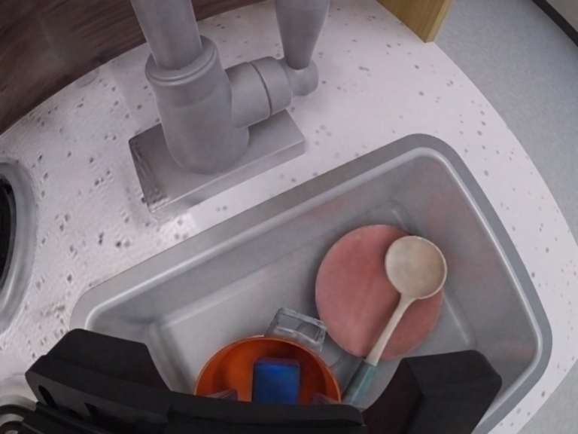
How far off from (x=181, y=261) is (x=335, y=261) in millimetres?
109

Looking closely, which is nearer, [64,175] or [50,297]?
[50,297]

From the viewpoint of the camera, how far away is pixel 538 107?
3.271ft

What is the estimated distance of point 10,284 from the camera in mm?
125

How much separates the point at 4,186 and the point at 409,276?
12.00 inches

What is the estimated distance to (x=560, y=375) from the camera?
0.407 ft

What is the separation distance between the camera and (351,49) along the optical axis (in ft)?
0.647

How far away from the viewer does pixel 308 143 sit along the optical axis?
0.554 ft

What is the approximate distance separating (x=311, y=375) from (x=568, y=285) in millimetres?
201

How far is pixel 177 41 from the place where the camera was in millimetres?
80

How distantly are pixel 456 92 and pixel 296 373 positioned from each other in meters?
0.227

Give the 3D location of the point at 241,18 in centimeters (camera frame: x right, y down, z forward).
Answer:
(-4.0, -16.4, 20.7)

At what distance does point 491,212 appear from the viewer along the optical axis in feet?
0.514

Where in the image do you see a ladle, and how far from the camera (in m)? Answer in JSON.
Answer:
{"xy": [408, 270], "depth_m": 0.207}

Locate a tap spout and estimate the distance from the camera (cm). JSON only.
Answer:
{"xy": [174, 22], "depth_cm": 7.3}

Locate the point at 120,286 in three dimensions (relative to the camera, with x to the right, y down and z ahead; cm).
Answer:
(-8.9, 3.7, 13.7)

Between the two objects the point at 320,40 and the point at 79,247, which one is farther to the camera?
the point at 320,40

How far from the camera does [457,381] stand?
4.2cm

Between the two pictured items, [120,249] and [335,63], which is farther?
[335,63]
